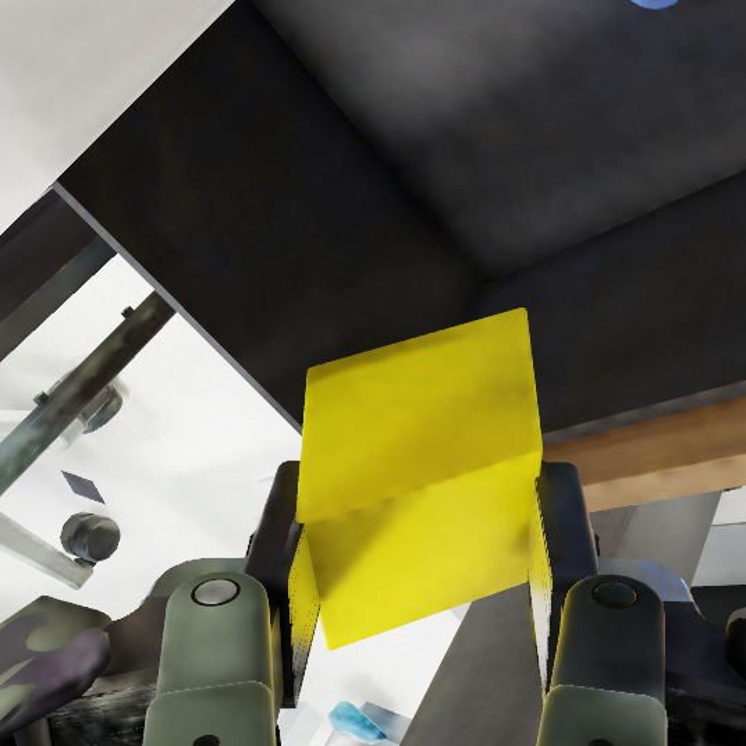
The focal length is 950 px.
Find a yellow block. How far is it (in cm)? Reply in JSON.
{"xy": [440, 457], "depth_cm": 14.4}
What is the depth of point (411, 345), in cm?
15.8
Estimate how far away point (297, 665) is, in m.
0.132
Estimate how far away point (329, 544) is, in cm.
14.3
